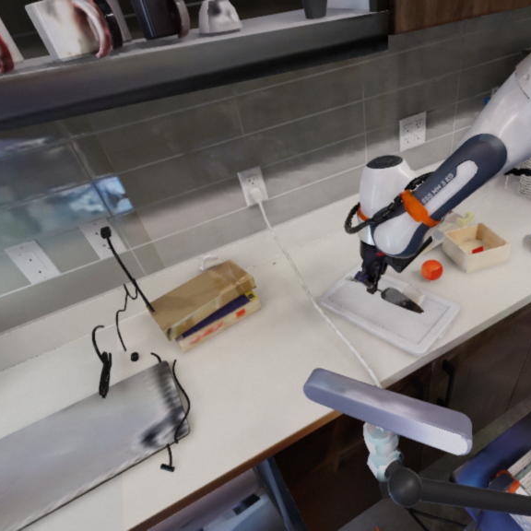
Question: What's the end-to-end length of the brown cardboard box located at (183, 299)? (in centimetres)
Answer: 27.5

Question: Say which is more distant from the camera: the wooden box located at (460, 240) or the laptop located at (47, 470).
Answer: wooden box

